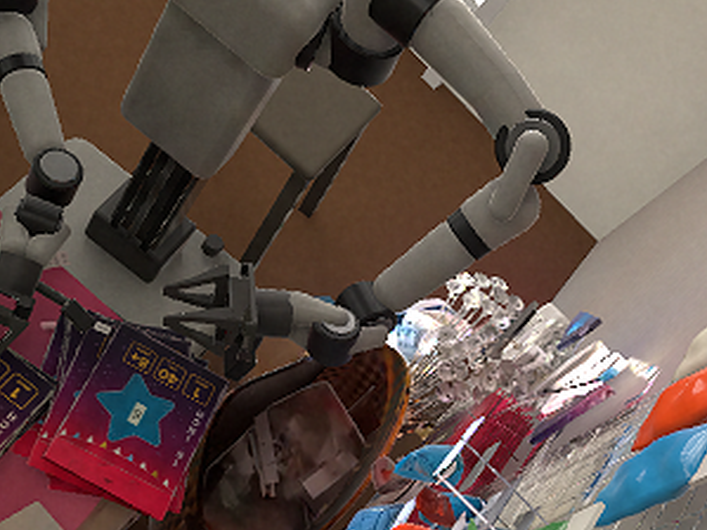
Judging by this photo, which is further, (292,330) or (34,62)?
(34,62)

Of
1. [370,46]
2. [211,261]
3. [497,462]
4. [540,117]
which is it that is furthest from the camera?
[211,261]

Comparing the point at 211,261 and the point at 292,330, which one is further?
the point at 211,261

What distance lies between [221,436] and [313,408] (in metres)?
0.233

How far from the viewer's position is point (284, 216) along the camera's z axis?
84.33 inches

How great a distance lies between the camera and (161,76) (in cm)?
146.8

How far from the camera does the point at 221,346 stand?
1212mm

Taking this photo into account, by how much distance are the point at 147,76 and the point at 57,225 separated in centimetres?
26.0

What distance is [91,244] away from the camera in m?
2.026

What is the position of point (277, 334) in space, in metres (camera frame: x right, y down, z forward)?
(-0.089, 0.082, 1.234)

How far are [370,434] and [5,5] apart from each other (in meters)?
1.057

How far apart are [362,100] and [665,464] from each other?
1.368 metres

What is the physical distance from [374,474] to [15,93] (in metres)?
0.771

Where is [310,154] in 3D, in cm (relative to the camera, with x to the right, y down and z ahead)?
(-8.2, -21.3, 205.9)

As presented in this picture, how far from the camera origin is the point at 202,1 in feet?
4.274

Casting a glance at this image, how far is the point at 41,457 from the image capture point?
4.421 feet

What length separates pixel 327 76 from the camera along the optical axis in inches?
85.77

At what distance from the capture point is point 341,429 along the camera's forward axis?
2036mm

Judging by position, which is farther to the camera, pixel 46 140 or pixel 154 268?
pixel 154 268

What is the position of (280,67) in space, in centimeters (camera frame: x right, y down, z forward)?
(-9.0, -24.4, 132.0)

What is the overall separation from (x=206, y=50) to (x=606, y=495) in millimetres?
769

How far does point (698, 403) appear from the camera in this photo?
3.412 ft

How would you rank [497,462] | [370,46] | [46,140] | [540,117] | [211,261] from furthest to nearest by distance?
[211,261], [497,462], [46,140], [370,46], [540,117]
